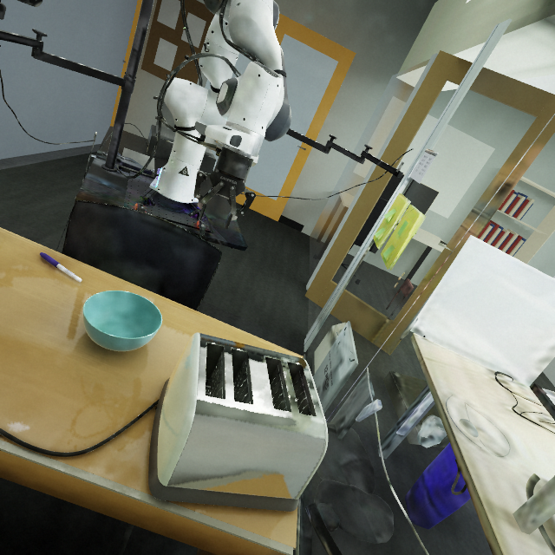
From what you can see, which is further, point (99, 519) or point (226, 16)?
point (99, 519)

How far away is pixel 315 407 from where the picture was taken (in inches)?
26.35

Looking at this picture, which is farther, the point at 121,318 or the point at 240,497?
the point at 121,318

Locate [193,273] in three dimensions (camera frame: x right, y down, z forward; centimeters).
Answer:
(-27.4, -1.3, 118.7)

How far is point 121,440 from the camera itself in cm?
65.2

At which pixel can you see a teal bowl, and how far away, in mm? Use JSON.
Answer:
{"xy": [103, 316], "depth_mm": 875}

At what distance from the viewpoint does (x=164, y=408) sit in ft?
2.238

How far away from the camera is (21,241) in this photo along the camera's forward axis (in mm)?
1004

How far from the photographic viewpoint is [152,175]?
1.570 m

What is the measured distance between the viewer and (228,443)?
57.1cm

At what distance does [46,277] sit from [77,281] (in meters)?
0.071

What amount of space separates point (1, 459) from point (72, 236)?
66.9 cm

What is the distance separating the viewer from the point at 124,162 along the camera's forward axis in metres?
1.516

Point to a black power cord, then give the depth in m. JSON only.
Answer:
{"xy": [48, 453], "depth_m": 0.579}

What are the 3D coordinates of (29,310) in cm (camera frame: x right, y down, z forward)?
(-55.5, 7.5, 81.2)

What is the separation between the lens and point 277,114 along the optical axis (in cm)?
85.2

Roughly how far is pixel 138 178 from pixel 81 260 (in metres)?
0.518

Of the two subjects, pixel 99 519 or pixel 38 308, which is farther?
pixel 99 519

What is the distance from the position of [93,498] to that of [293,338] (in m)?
2.128
